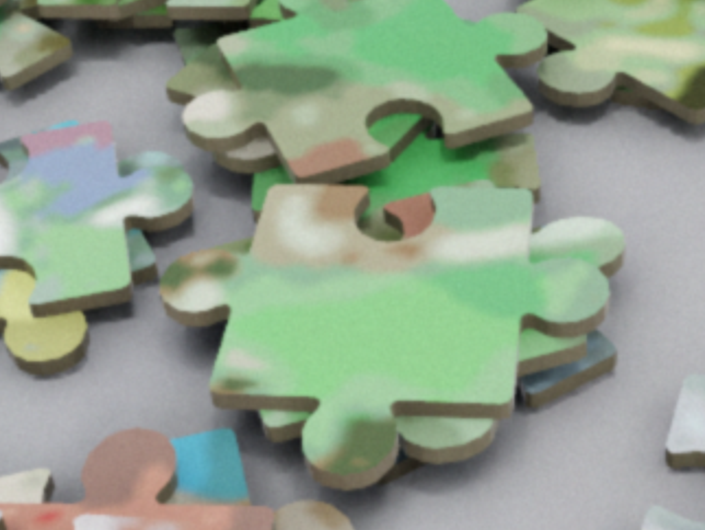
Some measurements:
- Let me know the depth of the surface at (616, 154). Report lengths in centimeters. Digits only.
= 16.2
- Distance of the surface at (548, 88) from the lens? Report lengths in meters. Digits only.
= 0.165
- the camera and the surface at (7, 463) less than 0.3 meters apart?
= Yes.
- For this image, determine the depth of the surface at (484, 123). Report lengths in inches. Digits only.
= 6.1
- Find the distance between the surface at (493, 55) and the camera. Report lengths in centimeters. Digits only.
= 16.3
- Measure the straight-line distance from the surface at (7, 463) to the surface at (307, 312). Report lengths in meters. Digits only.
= 0.028
